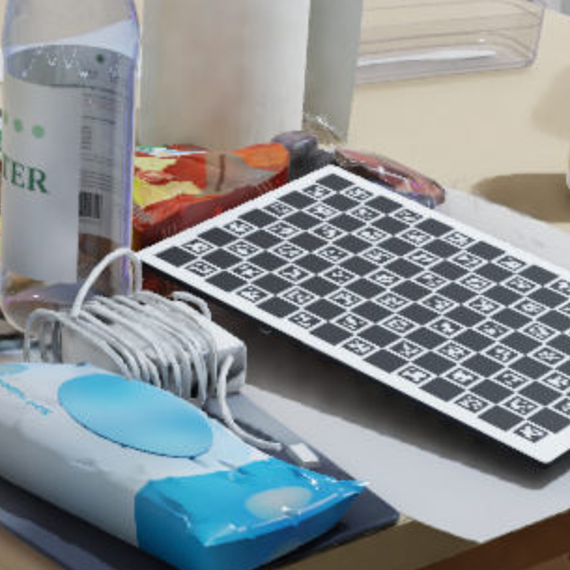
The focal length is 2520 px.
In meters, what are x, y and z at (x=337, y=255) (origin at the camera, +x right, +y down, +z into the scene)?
(0.032, -0.018, 1.544)

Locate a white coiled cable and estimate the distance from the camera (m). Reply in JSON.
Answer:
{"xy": [105, 337], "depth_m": 1.394}

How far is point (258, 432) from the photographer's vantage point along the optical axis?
1394 millimetres

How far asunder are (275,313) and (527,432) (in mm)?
174

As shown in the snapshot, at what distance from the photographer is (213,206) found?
1571 mm

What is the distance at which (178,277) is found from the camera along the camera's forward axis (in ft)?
4.90

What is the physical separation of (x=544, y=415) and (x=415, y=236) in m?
0.21

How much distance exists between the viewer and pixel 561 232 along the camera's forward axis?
1.70m

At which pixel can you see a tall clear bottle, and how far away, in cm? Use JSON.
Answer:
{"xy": [62, 139], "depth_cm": 142.4}

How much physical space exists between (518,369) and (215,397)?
174mm

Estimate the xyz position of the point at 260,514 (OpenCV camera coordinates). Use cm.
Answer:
(-1.2, 11.3, 124.5)

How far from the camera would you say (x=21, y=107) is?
142.6 centimetres

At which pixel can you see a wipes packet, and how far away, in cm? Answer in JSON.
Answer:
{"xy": [182, 511], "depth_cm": 123.5}

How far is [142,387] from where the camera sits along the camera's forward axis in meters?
1.37

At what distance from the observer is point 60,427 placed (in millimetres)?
1305

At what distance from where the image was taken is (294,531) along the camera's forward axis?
4.129 feet
